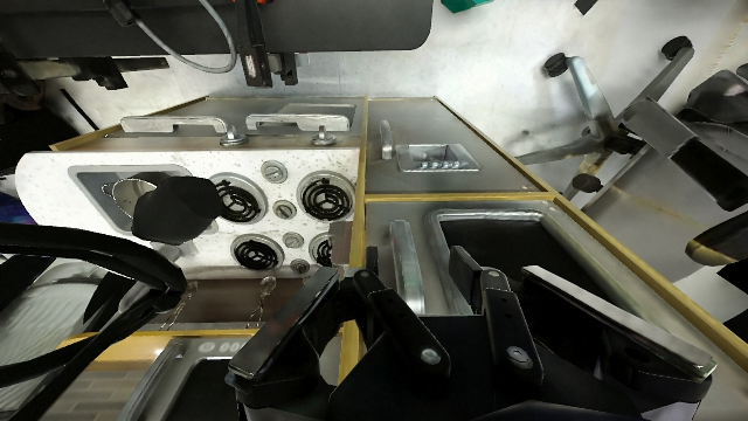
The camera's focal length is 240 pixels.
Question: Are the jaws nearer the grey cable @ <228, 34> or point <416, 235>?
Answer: point <416, 235>

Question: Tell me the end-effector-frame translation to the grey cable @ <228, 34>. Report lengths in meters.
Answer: 0.155 m left / 0.171 m up / 0.090 m forward

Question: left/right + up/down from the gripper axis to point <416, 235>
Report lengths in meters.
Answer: 0.021 m right / 0.019 m down

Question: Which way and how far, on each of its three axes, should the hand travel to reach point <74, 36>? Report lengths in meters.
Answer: 0.342 m left / 0.187 m up / 0.139 m forward

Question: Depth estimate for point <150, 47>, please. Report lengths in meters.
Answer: 0.258 m

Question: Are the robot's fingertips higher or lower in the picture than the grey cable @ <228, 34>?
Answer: lower

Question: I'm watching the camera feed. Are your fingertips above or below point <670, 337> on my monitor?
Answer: above

